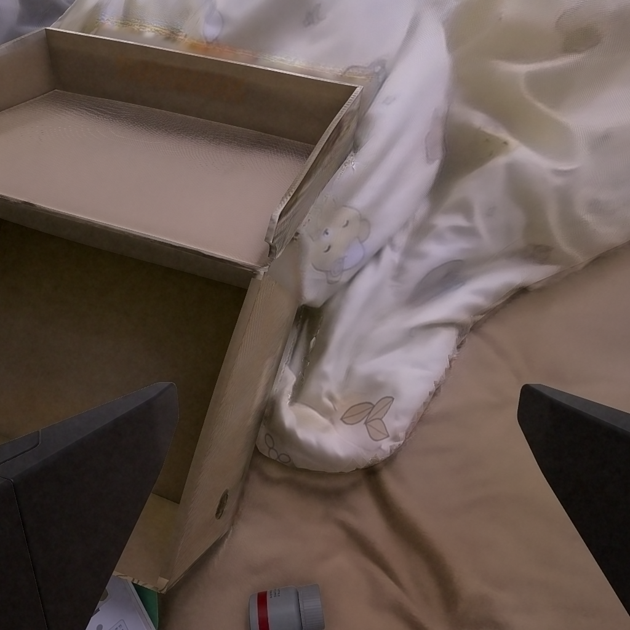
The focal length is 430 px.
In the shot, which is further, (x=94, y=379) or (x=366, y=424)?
(x=94, y=379)

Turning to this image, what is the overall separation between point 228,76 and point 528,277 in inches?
12.71

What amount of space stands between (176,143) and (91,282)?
13.9cm

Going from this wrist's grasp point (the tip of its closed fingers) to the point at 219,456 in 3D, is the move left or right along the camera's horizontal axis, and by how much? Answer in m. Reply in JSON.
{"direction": "left", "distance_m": 0.066}

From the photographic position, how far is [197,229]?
26.0 cm

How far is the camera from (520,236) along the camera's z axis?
385mm

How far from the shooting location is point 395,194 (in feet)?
1.14

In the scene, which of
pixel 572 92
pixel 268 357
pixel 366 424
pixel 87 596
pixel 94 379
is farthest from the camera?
pixel 572 92

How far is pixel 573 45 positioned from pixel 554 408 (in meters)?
0.44

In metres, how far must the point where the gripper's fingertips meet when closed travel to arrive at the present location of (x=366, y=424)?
0.24

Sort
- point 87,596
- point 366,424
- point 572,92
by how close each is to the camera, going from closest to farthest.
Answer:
point 87,596 → point 366,424 → point 572,92

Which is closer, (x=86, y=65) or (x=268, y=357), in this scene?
(x=268, y=357)

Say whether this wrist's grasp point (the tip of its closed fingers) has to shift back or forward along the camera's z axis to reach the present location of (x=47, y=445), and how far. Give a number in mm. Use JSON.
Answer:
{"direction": "back", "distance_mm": 41}

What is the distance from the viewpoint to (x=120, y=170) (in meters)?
0.30

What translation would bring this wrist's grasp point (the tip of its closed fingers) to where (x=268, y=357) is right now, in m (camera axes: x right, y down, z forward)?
(-0.041, 0.007, 0.190)

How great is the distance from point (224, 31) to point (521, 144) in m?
0.28

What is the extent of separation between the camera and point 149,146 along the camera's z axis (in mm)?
325

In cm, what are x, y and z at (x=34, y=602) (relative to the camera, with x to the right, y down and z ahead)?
(-4.0, 4.1, 6.1)

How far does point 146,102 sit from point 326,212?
0.20 meters

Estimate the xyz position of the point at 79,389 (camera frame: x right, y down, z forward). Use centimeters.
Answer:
(-19.7, 6.2, 35.7)

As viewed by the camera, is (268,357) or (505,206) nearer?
(268,357)

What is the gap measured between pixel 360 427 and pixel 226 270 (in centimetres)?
15.9

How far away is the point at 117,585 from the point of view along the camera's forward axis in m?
0.28

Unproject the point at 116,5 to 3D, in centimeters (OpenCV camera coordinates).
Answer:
(-20.7, -32.3, 44.7)

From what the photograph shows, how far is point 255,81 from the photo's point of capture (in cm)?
35.1

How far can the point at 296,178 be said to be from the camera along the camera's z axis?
0.25 meters

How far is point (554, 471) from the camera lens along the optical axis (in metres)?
0.09
